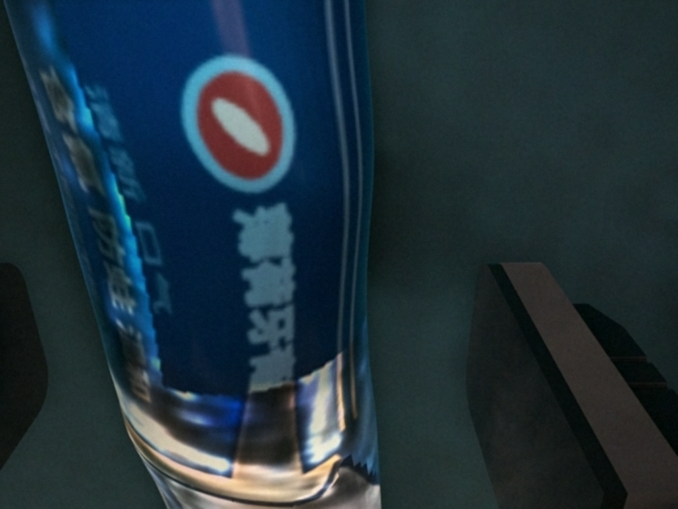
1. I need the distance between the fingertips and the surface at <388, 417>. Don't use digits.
Five centimetres
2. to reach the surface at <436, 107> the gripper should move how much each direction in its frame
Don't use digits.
Three centimetres to the right, two centimetres up, three centimetres forward
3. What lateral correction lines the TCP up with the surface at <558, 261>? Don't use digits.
Five centimetres to the right
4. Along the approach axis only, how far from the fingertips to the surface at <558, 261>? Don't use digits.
Three centimetres
